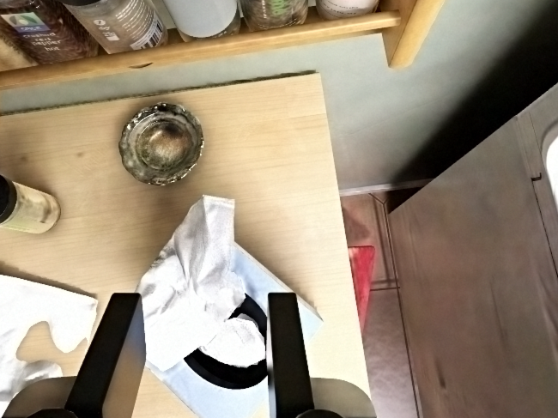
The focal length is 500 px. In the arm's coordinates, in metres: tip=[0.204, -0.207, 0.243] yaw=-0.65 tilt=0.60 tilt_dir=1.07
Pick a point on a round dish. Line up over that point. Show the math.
Round dish: pixel (154, 142)
Going straight down, the gripper lands at: (267, 295)
Offset right in the image ≈ -0.134 m
Offset up in the image ≈ 0.161 m
Image right, in the arm's axes = (cos(yaw), sin(yaw)) = (cos(-0.65), sin(-0.65)) = (0.796, -0.605)
Image up, in the arm's axes = (-sin(yaw), cos(yaw)) = (0.605, 0.796)
Move = offset right · image right + offset up · image up = -0.134 · (0.796, -0.605) + 0.161 · (0.605, 0.796) = (-0.009, 0.209) m
Target = tip + move = (0.204, -0.207) + (-0.009, 0.209) = (0.195, 0.002) m
Length of the move = √((-0.009)² + 0.209²) = 0.209 m
Lined up before the move (within 0.02 m)? 0.209 ≥ 0.02, so no
